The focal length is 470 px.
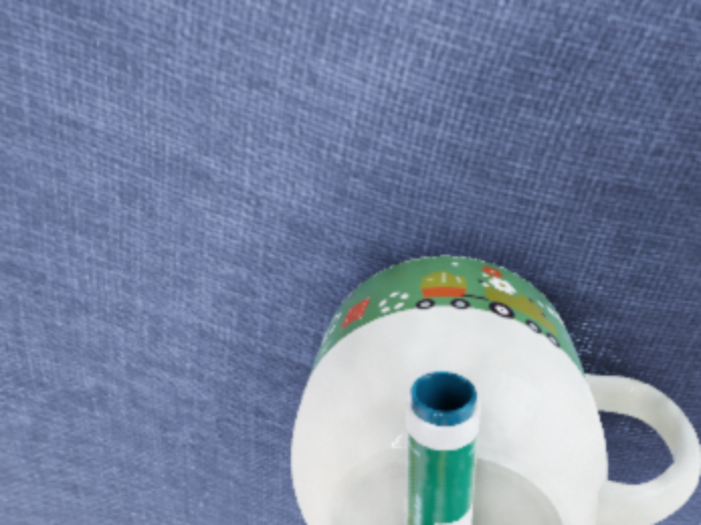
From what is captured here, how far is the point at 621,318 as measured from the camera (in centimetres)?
19.9

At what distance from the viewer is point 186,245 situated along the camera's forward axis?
225mm

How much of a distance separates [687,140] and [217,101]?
0.612 ft

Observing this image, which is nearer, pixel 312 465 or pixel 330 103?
pixel 312 465

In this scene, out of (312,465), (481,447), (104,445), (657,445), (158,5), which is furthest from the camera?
(104,445)

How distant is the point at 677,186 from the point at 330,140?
142 millimetres

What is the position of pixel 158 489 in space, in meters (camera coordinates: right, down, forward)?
(-0.108, 0.130, 0.295)

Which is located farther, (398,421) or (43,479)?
(43,479)

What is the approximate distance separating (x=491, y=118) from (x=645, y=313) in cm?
11.3

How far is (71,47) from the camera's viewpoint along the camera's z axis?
198 millimetres

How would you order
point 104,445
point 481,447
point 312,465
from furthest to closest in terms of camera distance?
1. point 104,445
2. point 312,465
3. point 481,447

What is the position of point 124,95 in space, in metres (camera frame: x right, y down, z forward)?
(-0.090, -0.068, 0.202)

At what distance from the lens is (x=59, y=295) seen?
24.9 cm

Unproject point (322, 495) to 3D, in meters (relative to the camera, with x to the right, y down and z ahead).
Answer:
(-0.008, 0.072, 0.153)

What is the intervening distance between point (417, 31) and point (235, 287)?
0.453 ft

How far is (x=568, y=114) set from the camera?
0.557 feet

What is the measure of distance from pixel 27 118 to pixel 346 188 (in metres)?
0.14

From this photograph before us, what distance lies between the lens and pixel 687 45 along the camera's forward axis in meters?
0.15

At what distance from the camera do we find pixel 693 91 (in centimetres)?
15.8

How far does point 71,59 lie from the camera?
200mm

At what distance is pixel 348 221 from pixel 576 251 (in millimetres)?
99

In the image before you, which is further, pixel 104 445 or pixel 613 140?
pixel 104 445

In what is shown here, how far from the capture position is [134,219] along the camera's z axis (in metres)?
0.22
